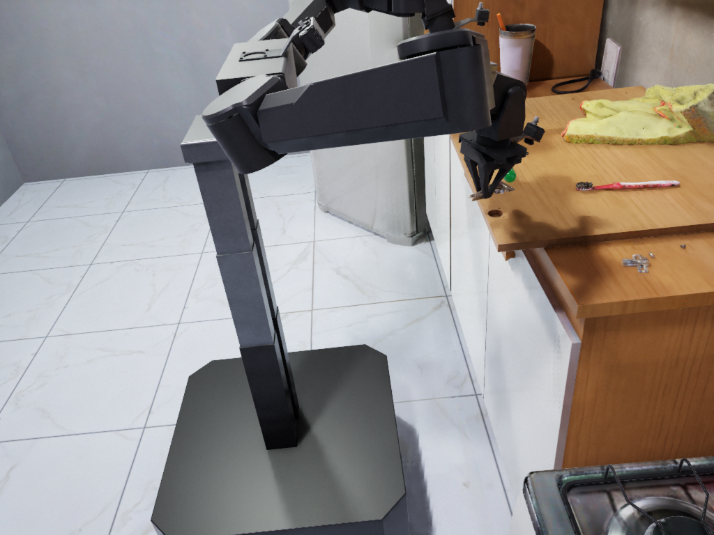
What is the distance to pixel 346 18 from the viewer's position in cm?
235.5

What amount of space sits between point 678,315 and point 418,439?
3.562 ft

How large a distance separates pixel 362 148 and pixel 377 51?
1.507 feet

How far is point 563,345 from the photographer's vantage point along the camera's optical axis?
922 millimetres

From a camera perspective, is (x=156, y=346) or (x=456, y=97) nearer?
(x=456, y=97)

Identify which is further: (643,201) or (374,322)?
(374,322)

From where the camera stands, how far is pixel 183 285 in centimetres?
265.6

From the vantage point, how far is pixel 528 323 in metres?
1.117

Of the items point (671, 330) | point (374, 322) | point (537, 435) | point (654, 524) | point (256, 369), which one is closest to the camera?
point (654, 524)

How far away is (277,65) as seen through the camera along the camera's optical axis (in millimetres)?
980

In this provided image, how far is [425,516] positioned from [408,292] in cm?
103.0

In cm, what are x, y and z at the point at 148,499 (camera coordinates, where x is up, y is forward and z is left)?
(-68.2, 171.7, 61.4)

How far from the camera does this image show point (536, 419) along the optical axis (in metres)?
1.127

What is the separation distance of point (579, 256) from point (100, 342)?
2020mm

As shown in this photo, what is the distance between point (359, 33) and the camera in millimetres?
2339

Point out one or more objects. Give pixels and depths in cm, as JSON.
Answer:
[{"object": "yellow cloth", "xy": [680, 108], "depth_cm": 117.2}, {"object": "stove grate", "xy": [610, 479], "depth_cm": 65.7}, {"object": "counter door", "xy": [533, 377], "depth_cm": 111.7}]

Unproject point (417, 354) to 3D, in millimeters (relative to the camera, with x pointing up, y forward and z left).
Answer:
(-318, 2122, -219)

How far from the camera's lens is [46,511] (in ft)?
5.624
